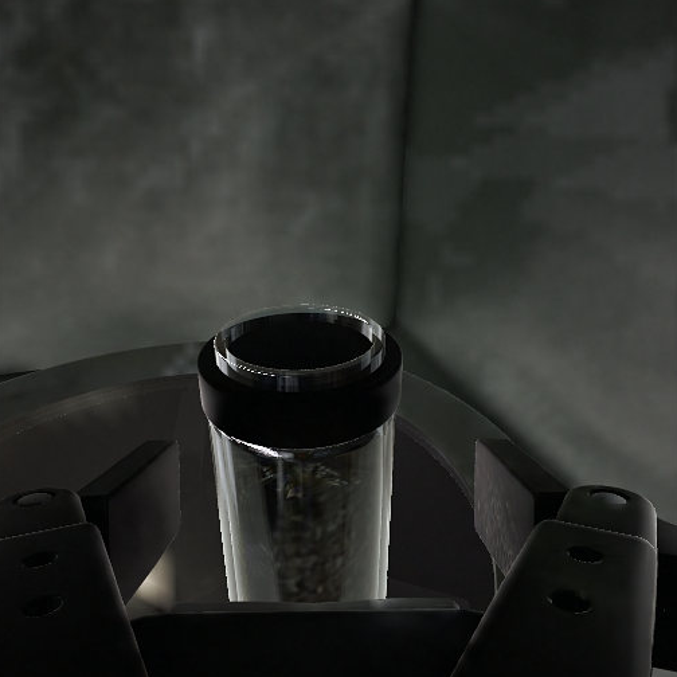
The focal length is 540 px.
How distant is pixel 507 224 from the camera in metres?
0.25

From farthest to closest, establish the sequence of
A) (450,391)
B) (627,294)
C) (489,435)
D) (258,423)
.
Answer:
(450,391)
(489,435)
(627,294)
(258,423)

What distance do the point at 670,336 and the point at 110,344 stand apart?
29.7 cm

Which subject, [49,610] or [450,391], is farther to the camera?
[450,391]

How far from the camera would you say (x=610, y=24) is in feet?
0.61

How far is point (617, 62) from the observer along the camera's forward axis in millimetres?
184

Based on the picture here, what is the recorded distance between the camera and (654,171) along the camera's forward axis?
176mm

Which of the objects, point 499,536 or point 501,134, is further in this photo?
point 501,134

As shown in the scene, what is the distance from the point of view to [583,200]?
0.678 ft

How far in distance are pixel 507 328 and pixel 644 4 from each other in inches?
5.41

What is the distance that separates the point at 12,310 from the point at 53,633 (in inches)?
12.65

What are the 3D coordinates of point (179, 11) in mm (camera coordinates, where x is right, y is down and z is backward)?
(-82, -169, -280)

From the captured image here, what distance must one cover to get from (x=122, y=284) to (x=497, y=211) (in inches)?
8.58

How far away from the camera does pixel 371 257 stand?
0.37 metres

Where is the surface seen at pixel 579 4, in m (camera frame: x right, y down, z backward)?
(0.087, -0.121, -0.196)

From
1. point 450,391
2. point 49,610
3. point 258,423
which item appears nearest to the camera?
point 49,610

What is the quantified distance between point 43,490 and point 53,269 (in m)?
0.27

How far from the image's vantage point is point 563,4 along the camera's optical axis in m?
0.20

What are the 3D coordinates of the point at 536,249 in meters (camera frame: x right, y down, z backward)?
(0.086, -0.039, -0.236)

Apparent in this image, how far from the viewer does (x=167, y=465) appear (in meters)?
0.11

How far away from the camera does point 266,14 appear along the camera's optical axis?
0.29 meters

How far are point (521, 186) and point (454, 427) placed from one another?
0.11 meters

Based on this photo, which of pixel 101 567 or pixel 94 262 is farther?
pixel 94 262
